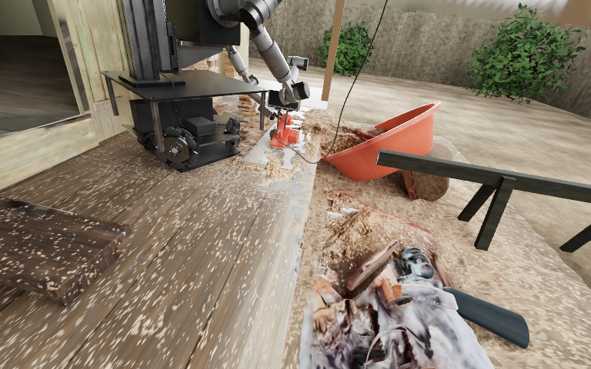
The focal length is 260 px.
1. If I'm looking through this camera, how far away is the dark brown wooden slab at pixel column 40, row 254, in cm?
57 cm
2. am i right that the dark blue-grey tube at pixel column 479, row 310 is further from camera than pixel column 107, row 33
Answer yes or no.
no
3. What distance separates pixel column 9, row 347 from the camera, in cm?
49 cm
